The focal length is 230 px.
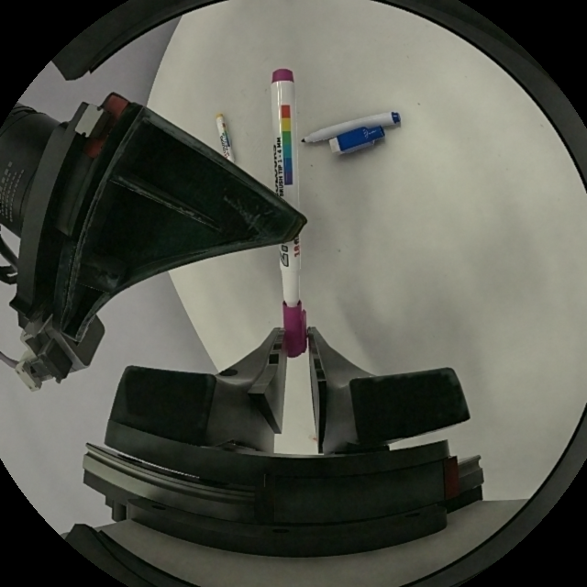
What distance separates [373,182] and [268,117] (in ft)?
0.428

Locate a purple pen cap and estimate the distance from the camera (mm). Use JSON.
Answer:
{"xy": [297, 335], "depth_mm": 138}

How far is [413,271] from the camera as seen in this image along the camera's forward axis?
0.153 meters

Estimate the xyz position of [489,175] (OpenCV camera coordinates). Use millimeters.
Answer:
(120, -72, 93)

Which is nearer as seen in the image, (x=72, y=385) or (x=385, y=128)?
(x=385, y=128)

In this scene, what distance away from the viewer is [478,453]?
0.142 meters

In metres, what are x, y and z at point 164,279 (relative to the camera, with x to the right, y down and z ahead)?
(-0.346, -0.038, 0.556)

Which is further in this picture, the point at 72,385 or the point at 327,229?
the point at 72,385

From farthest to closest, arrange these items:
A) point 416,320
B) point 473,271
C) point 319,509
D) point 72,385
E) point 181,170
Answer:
point 72,385
point 416,320
point 473,271
point 181,170
point 319,509

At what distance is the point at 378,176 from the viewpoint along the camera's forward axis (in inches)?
5.69

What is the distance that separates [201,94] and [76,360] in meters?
0.363

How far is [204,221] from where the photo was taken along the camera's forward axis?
0.264ft

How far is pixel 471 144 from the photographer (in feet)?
0.302

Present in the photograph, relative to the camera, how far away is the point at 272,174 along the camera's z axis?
0.208m

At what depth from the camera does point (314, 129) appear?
161 mm

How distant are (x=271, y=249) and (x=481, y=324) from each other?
8.29 inches

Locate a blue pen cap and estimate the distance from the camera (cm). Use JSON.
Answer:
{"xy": [357, 135], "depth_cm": 12.9}

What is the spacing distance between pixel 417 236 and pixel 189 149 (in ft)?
0.477

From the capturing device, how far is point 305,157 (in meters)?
0.177

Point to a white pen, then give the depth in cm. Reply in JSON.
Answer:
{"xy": [289, 159], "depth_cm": 8.6}
